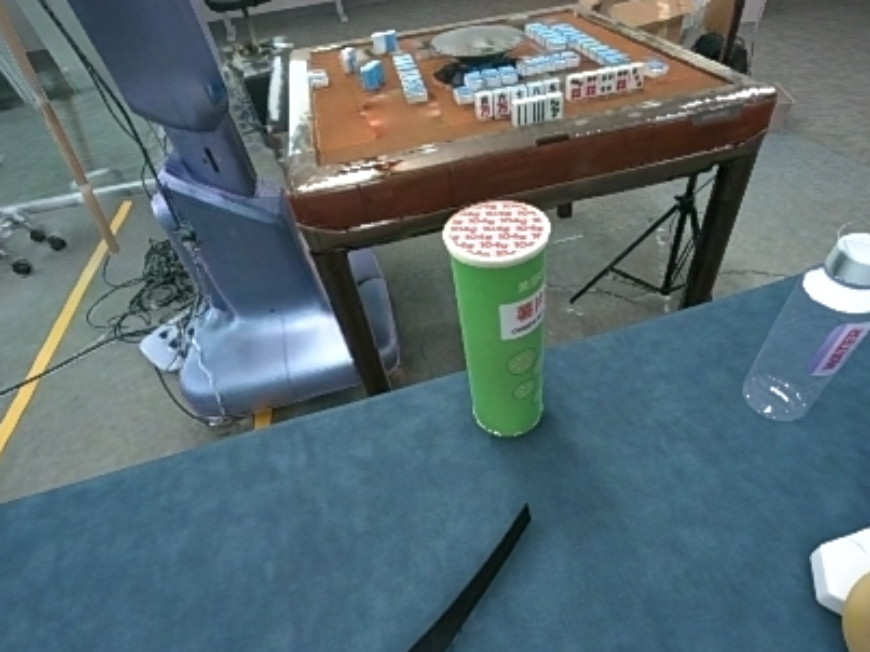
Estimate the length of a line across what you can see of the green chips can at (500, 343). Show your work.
True size ≈ 6.2 cm
Edge pixels: (464, 347), (543, 339)
Size in pixels = √((543 - 464)² + (347 - 339)²) = 79 px
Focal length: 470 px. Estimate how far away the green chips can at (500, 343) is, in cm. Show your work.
Depth = focal length × true size / size in pixels = 470 × 6.2 / 79 = 36.9 cm
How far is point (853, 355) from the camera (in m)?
0.473
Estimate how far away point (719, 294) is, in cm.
168.3
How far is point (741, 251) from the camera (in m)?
1.841
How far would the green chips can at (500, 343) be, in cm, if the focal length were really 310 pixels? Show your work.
Depth = focal length × true size / size in pixels = 310 × 6.2 / 79 = 24.3 cm
